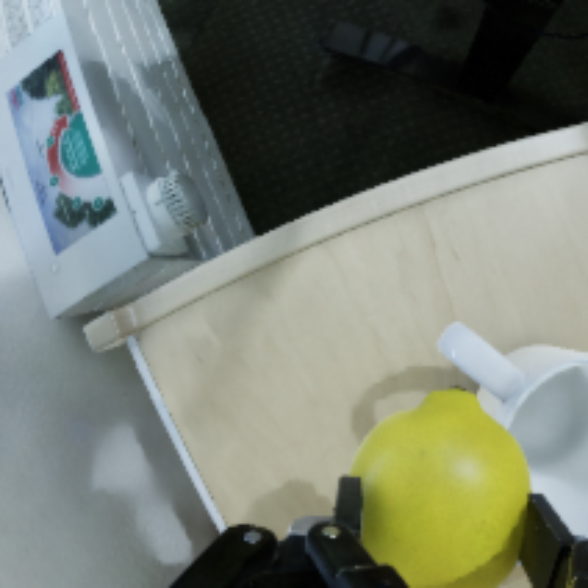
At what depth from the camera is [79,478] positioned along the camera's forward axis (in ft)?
1.23

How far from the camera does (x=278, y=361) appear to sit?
0.31 meters

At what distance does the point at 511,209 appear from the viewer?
284mm

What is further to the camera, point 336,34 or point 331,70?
point 331,70

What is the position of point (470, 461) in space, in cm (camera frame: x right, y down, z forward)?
(5.2, 4.8, 13.3)

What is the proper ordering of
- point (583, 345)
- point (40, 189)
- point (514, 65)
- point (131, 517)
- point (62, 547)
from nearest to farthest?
point (583, 345) → point (62, 547) → point (131, 517) → point (40, 189) → point (514, 65)

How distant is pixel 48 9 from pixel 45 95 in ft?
0.36

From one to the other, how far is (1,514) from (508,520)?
32.2 centimetres

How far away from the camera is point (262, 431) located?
0.31 metres

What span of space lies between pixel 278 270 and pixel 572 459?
0.22 meters

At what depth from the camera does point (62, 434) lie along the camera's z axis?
1.260 ft

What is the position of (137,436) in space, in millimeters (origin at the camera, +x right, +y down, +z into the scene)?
(-166, 140, 486)

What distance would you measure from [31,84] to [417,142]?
0.72 m

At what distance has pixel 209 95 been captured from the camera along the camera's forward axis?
3.384 feet

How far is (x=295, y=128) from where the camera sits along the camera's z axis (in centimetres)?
100.0

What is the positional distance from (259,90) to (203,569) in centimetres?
105.0

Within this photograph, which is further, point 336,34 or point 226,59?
point 226,59

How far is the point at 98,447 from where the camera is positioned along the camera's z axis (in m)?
0.42

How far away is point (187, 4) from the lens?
104.0cm

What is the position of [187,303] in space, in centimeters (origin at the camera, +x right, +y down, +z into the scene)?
(-6.9, 0.4, 31.8)

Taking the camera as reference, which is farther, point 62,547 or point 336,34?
point 336,34

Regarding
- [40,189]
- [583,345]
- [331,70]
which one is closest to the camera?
[583,345]

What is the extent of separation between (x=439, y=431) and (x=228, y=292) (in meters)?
0.20
